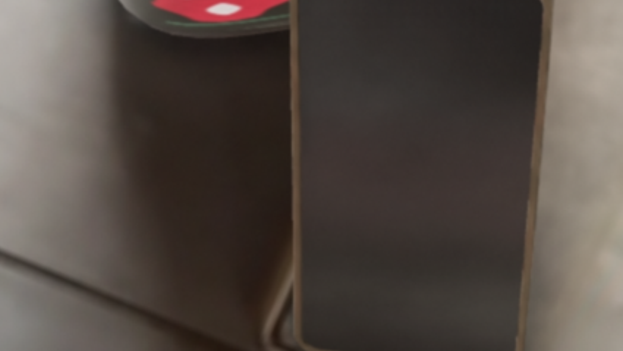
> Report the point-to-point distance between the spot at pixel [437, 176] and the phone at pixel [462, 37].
about 5.0 cm
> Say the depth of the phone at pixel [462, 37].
about 79.3 cm
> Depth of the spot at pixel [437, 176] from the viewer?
about 83.1 cm
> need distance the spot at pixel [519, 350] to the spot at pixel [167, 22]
about 12.3 cm
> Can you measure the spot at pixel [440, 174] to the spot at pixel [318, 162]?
about 3.0 cm
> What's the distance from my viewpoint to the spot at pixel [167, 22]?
about 87.6 cm
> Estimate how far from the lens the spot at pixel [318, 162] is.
about 83.2 cm
